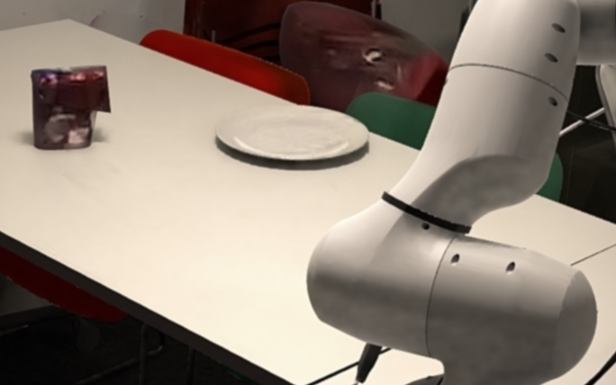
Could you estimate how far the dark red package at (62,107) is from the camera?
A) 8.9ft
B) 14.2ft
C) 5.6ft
A)
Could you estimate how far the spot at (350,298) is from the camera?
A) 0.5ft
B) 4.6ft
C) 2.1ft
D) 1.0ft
B)
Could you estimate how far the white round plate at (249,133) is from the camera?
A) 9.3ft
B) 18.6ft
A)
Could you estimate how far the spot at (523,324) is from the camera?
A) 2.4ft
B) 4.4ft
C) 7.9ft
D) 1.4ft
B)
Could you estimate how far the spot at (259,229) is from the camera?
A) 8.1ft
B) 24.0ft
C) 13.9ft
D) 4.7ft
A)
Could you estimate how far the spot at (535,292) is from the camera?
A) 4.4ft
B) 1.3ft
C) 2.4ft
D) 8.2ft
A)
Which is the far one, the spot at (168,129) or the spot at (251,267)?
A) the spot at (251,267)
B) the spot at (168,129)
B)
